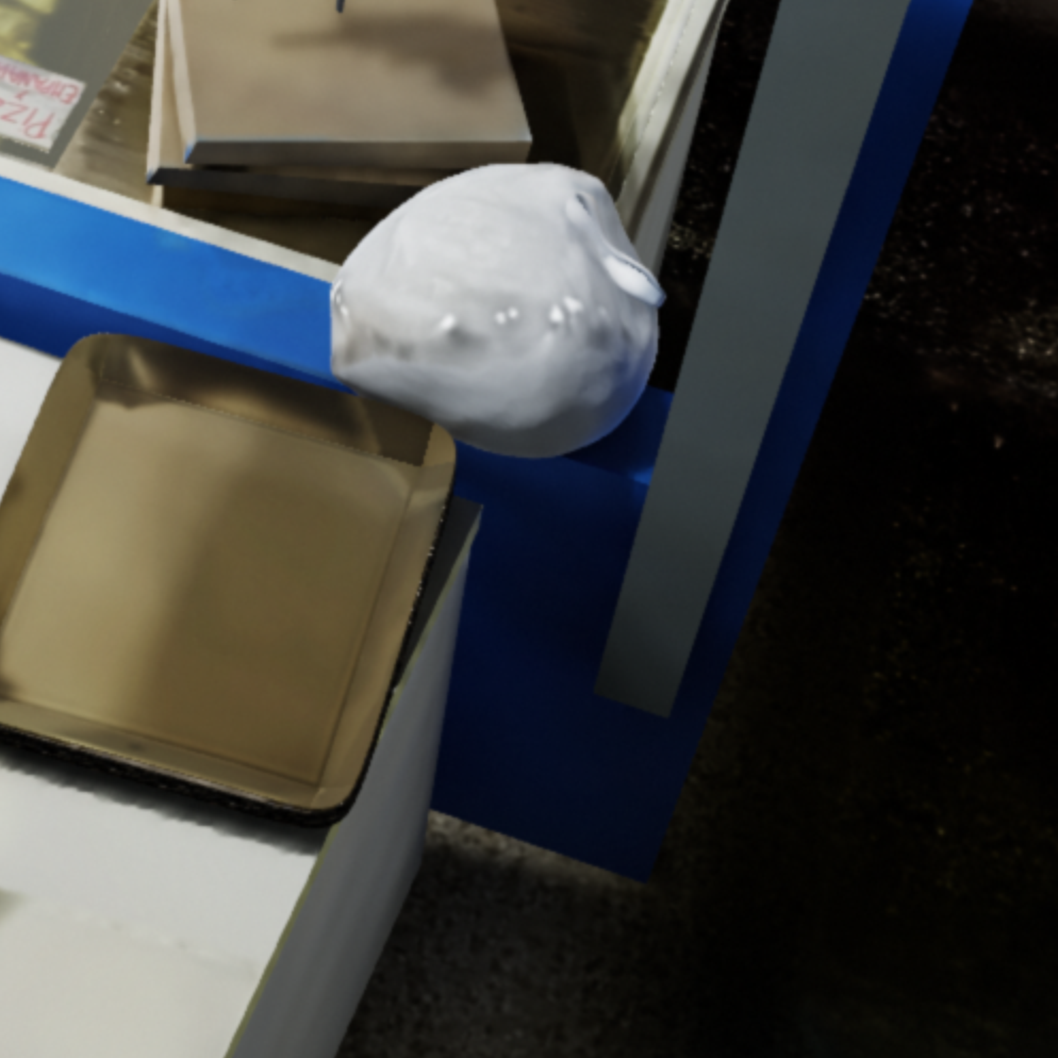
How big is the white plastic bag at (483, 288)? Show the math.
Physical size ≈ 28.3 cm
Edges: (367, 236), (653, 366)
Size in pixels = √((653 - 367)² + (366 - 236)²) = 314 px
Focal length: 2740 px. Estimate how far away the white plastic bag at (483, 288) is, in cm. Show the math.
Distance = focal length × physical size / size in pixels = 2740 × 28.3 / 314 = 246.9 cm
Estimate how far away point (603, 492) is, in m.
2.52
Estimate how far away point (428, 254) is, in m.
2.43
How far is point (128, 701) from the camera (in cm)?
231.8
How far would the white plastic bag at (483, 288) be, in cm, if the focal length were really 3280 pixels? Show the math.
Distance = focal length × physical size / size in pixels = 3280 × 28.3 / 314 = 295.6 cm
